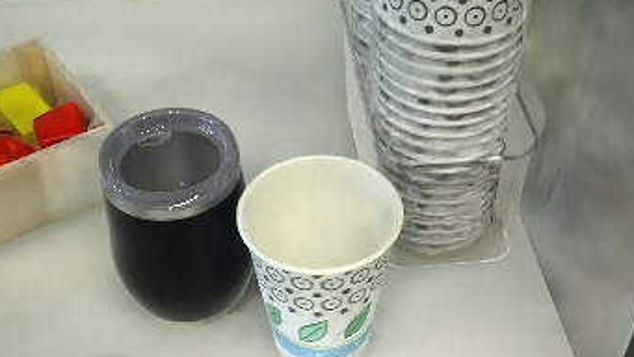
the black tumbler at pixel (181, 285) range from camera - 493 millimetres
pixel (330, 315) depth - 462 millimetres
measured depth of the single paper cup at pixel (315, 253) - 532 millimetres
